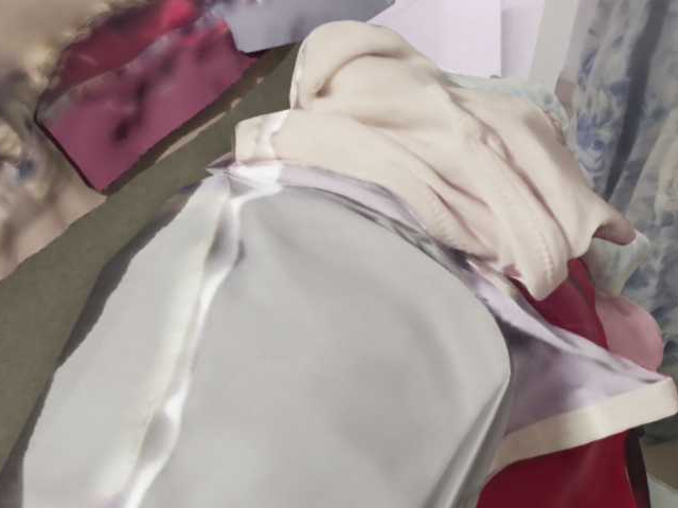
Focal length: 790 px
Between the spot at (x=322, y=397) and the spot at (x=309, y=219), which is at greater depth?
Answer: Looks like the spot at (x=309, y=219).
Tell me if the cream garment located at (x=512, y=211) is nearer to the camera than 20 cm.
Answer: no
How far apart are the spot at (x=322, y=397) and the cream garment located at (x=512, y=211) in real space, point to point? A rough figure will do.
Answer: 11 cm or so.
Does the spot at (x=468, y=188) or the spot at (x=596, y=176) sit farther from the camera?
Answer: The spot at (x=596, y=176), by depth.
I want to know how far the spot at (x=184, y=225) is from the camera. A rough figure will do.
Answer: About 24 cm.
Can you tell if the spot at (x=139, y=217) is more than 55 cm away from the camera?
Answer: no
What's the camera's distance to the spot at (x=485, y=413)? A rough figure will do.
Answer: It's about 20 cm away.
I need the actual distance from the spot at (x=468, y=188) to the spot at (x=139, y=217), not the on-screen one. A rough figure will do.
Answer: It comes to 12 cm.
